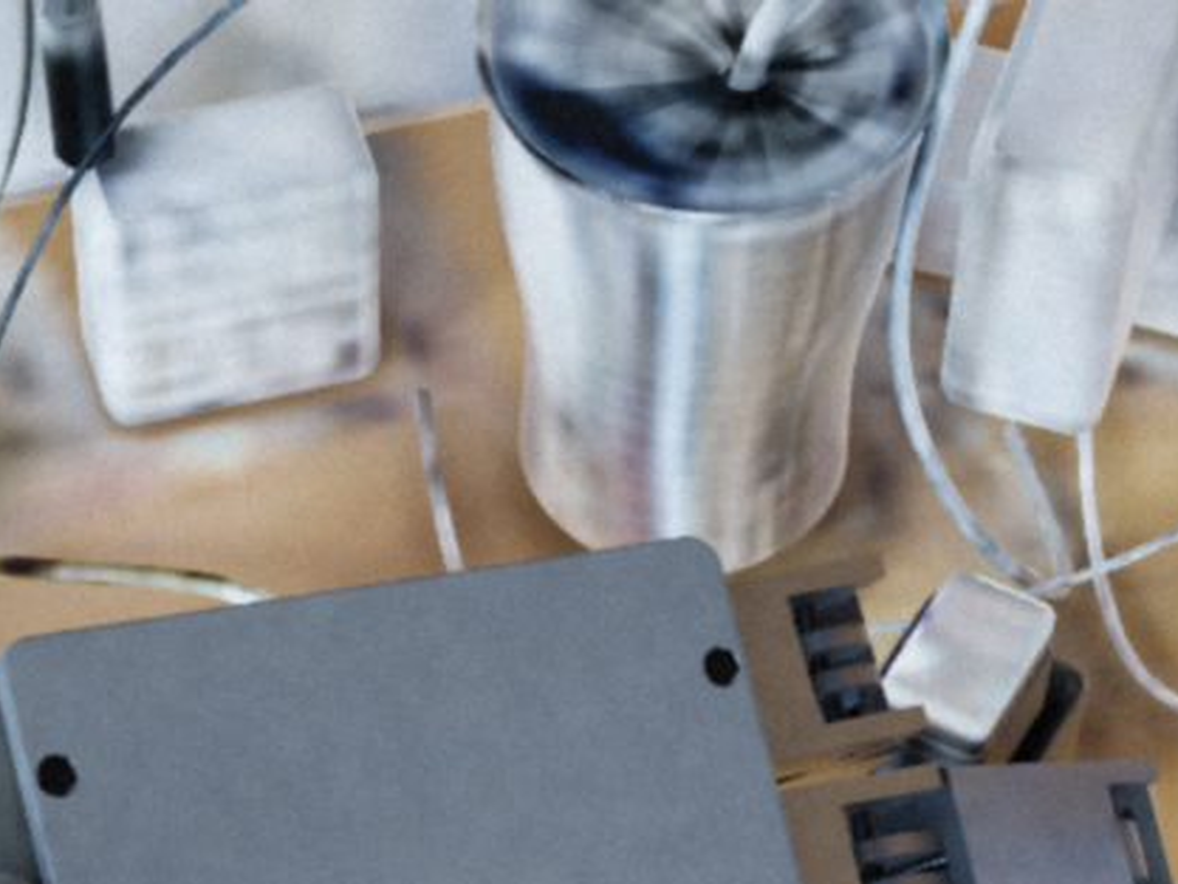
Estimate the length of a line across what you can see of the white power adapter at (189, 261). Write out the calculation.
True size ≈ 6.0 cm
Opposite edges: (79, 284), (378, 224)
Size in the image = √((378 - 79)² + (284 - 224)²) = 305 px
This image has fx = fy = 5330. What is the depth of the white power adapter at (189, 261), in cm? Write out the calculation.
Distance = focal length × true size / size in the image = 5330 × 6.0 / 305 = 104.9 cm
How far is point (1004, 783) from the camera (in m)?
0.727
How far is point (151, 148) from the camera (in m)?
1.018
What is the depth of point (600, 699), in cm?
68.9
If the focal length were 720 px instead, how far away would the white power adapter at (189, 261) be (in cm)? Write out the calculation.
Distance = focal length × true size / size in the image = 720 × 6.0 / 305 = 14.2 cm
